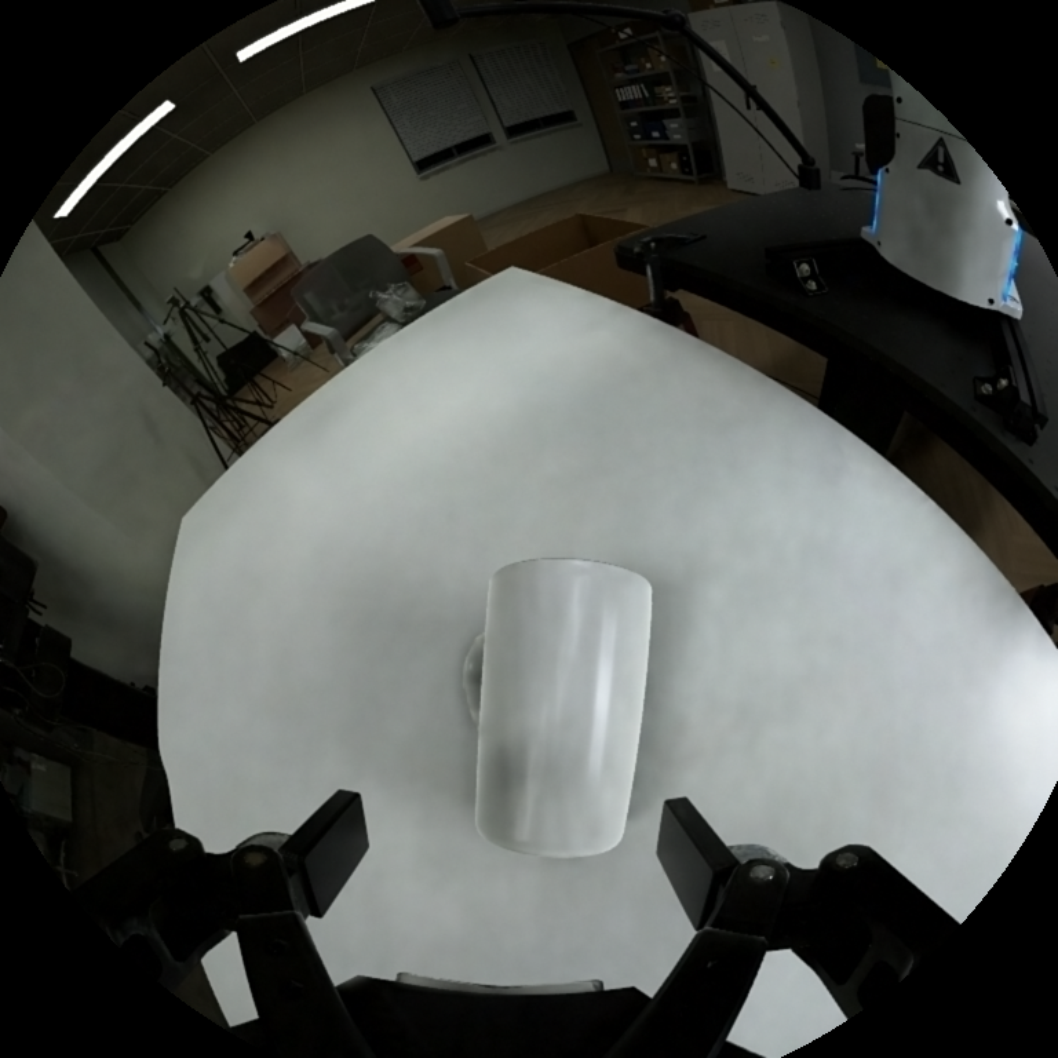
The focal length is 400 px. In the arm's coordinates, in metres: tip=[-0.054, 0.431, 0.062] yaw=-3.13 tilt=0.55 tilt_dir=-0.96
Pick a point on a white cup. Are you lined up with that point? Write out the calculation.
White cup: pixel (573, 652)
Going straight down, the gripper lands at: (545, 802)
Offset right in the image ≈ 0.015 m
Offset up in the image ≈ 0.060 m
Image right, in the arm's axes = (cos(yaw), sin(yaw)) = (cos(-3.13), sin(-3.13)) = (-1.000, -0.012)
Image up, in the arm's axes = (-sin(yaw), cos(yaw)) = (0.012, -1.000)
Move = offset right × image right + offset up × image up = 0.015 × (-1.000, -0.012) + 0.060 × (0.012, -1.000) = (-0.014, -0.060) m
Goal = tip + move = (-0.054, 0.431) + (-0.014, -0.060) = (-0.068, 0.371) m
Length of the move = √((-0.014)² + (-0.060)²) = 0.062 m
Lined up (within 0.02 m)? 0.062 ≥ 0.02, so no
